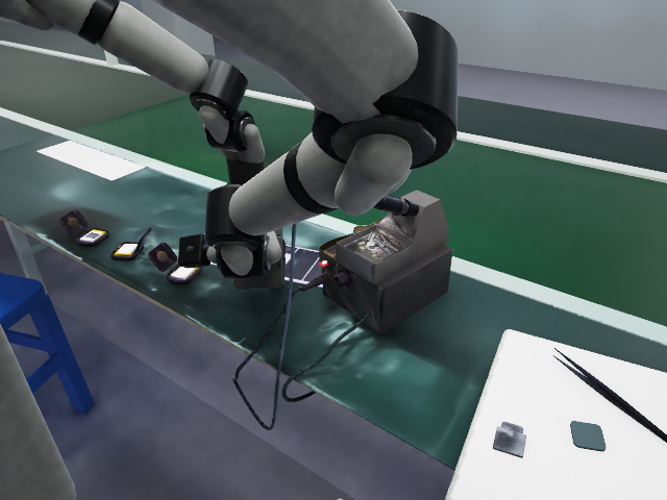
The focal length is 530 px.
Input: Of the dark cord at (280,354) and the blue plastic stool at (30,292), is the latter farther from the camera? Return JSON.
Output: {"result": true}
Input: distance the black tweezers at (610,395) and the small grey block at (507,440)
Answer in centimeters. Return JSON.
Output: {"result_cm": 13.4}
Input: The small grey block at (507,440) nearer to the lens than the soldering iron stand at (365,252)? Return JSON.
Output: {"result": true}
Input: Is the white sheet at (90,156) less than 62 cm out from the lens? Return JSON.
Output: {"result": false}
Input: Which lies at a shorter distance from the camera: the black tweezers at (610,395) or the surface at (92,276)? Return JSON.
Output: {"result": "black tweezers at (610,395)"}
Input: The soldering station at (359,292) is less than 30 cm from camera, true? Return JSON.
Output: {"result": false}
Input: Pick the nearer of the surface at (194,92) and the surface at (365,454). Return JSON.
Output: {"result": "surface at (194,92)"}
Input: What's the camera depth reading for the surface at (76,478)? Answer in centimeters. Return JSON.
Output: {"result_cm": 136.7}
